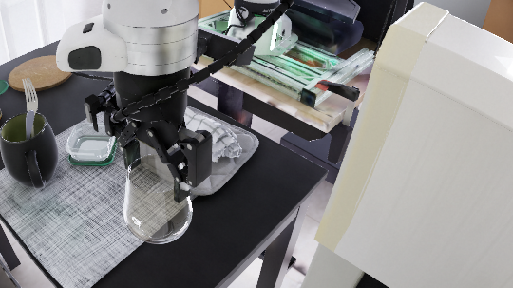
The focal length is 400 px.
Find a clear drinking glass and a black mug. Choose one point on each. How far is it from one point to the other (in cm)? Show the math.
Clear drinking glass: pixel (150, 204), depth ≈ 45.7 cm
Black mug: pixel (42, 157), depth ≈ 63.0 cm
Offset in the image plane ≈ 22.2 cm
Depth offset = 63.0 − 45.7 = 17.3 cm
Total distance = √(offset in the image plane² + depth offset²) = √(22.2² + 17.3²) = 28.1 cm
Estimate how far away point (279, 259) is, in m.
0.891
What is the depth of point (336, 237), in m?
0.282
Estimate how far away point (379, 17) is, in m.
1.207
